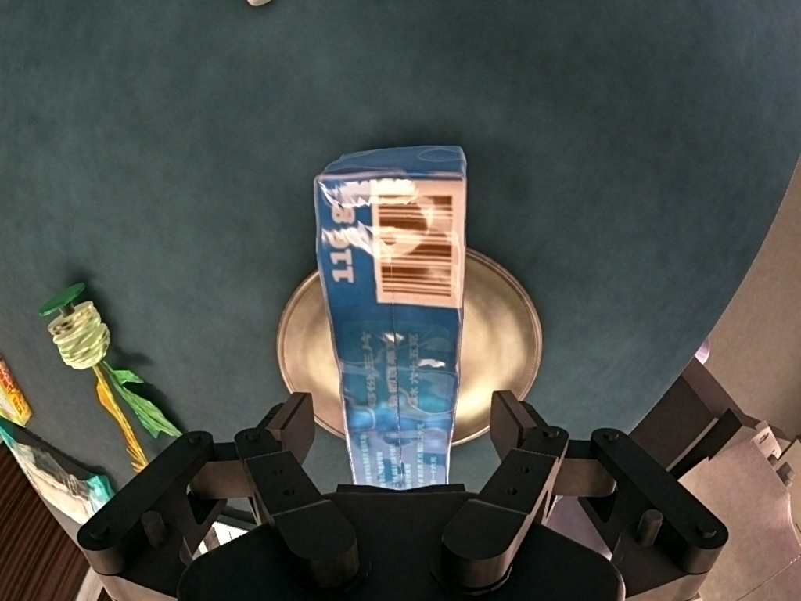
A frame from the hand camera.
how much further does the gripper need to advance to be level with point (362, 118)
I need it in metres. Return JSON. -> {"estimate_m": 0.009}
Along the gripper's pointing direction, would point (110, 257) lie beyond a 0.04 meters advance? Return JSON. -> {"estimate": false}
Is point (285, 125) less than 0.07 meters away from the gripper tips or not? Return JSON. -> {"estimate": false}
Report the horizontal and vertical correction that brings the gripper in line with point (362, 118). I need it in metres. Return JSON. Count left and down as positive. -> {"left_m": 0.017, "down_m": -0.122}
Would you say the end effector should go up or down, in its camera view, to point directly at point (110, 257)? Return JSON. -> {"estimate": "up"}
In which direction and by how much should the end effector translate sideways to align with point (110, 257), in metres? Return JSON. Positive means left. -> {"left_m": 0.171}
